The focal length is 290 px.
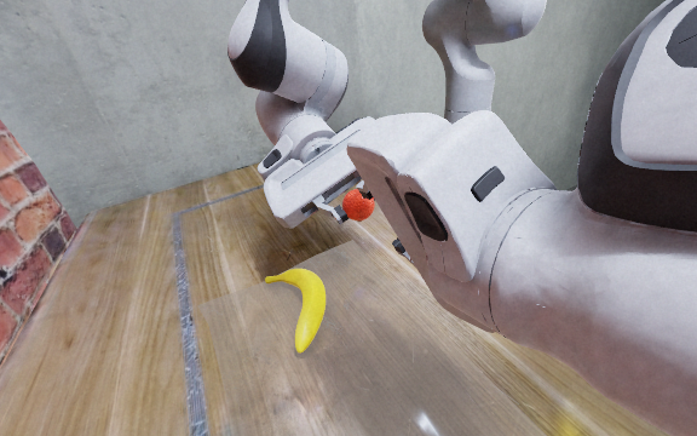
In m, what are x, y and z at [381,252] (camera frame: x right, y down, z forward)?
(0.061, 0.066, 0.544)

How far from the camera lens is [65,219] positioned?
0.729m

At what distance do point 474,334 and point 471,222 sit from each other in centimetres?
29.4

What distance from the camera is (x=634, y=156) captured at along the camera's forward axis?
10.4cm

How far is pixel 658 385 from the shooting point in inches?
3.73

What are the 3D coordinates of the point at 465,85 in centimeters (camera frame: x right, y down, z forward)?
(27.3, -31.3, 69.9)

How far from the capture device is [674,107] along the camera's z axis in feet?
0.322

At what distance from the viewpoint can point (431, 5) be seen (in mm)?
690

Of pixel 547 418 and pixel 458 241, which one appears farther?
pixel 547 418

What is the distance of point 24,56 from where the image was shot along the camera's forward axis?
26.59 inches

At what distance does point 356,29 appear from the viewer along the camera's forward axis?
3.427 ft

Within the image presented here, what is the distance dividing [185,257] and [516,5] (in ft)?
2.733

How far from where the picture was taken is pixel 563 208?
0.135m

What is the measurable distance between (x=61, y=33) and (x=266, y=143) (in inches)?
22.87

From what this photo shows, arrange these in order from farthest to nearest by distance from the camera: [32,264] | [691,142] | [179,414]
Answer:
[32,264] → [179,414] → [691,142]

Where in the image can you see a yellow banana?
(304, 281)

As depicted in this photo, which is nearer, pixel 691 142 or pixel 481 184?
pixel 691 142

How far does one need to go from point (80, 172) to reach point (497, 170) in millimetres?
1103
